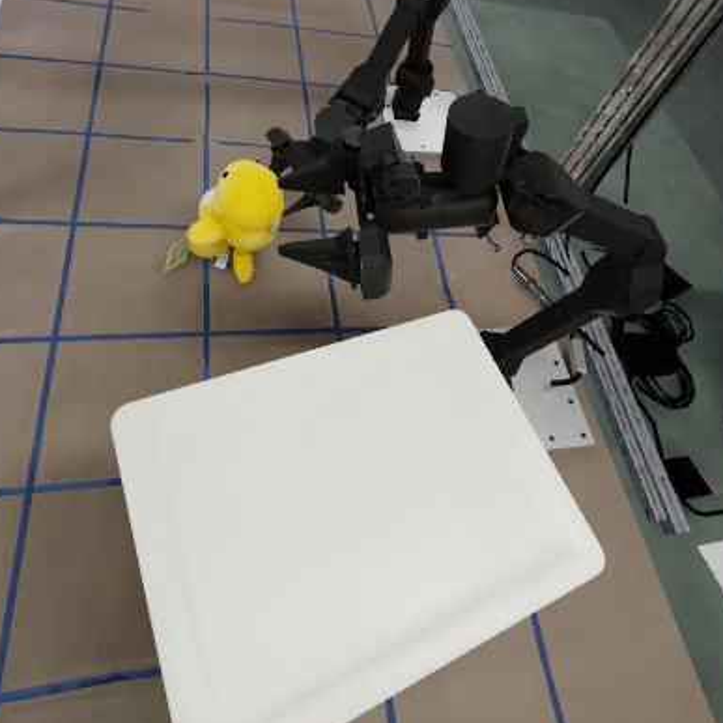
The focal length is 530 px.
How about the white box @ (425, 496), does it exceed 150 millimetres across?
yes
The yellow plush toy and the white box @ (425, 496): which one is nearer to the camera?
the white box
